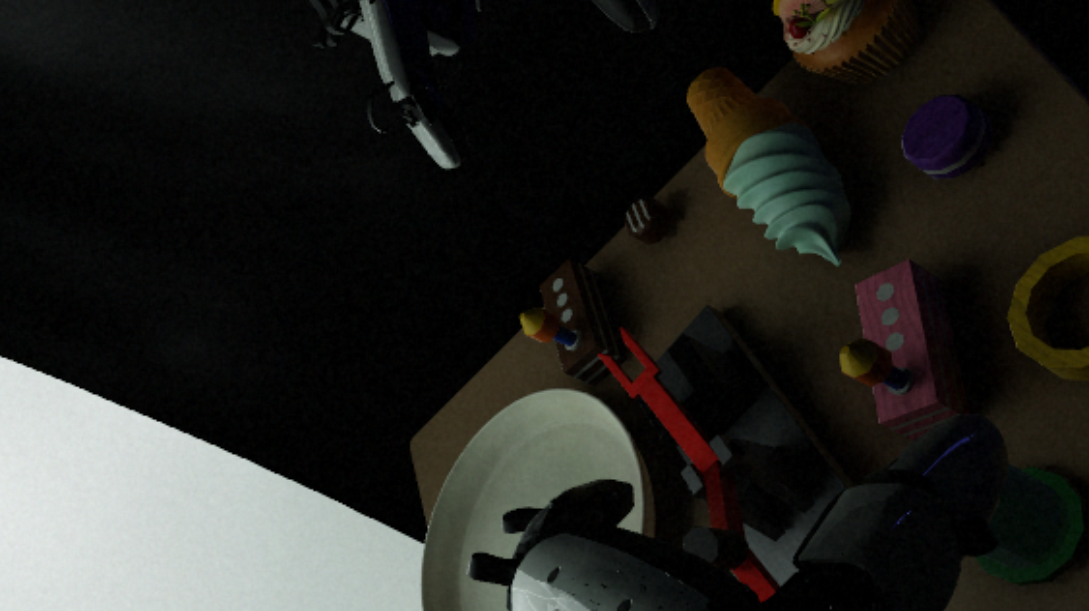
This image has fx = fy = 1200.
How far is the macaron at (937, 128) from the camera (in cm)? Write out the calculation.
True span ~ 4.0 cm
Edges: (916, 111), (977, 162)
Span in pixels = sqrt((977 - 916)**2 + (162 - 111)**2) = 80 px
Depth = focal length * true span / span in pixels = 1200 * 4.0 / 80 = 60.0 cm
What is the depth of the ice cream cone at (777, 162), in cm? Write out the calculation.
True span ~ 5.5 cm
Edges: (737, 199), (812, 131)
Span in pixels = sqrt((812 - 737)**2 + (199 - 131)**2) = 101 px
Depth = focal length * true span / span in pixels = 1200 * 5.5 / 101 = 65.3 cm
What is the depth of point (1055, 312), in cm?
54.2
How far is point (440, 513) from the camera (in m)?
0.821
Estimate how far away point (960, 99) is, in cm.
59.3
